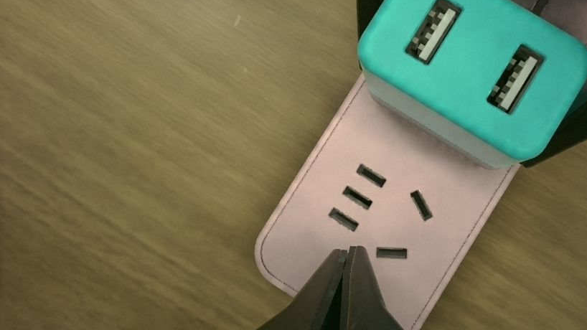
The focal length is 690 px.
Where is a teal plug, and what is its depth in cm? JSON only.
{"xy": [489, 74], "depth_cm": 12.7}
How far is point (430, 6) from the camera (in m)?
0.129
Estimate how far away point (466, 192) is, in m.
0.169
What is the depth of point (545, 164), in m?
0.195
